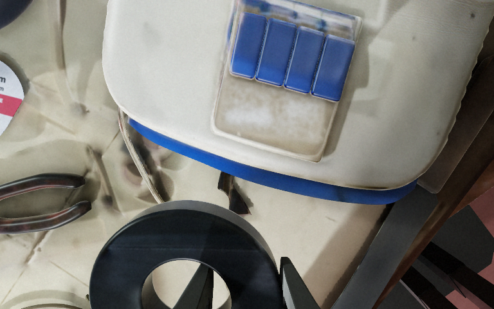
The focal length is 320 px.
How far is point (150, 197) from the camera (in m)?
0.284
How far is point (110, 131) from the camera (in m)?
0.278
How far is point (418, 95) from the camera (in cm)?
21.9
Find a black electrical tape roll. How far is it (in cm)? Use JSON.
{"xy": [202, 240], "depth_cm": 12.1}
